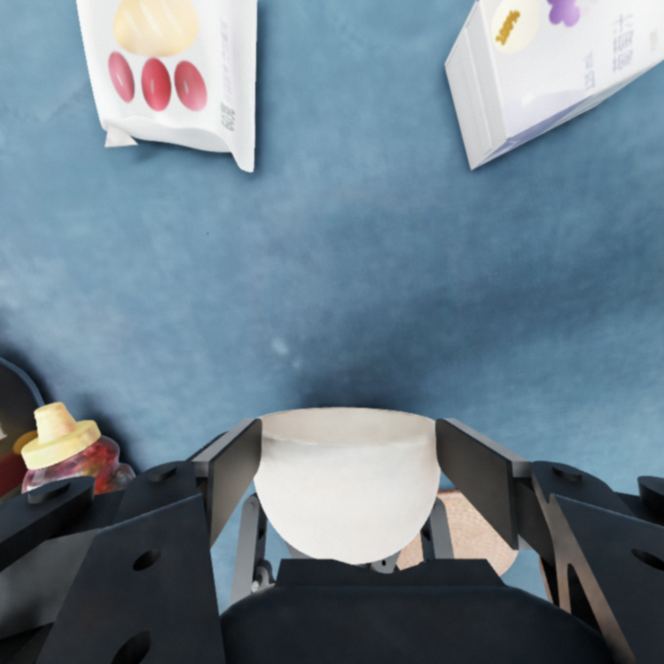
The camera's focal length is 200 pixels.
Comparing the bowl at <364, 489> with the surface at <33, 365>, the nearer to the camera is the bowl at <364, 489>.
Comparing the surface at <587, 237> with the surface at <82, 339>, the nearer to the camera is the surface at <587, 237>.
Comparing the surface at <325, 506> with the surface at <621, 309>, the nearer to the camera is the surface at <325, 506>.
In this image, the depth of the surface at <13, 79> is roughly 5.2 inches.
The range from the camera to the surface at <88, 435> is 6.8 inches.
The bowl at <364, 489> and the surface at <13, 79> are 13.0 inches apart.
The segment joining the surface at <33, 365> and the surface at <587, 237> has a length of 19.0 inches.
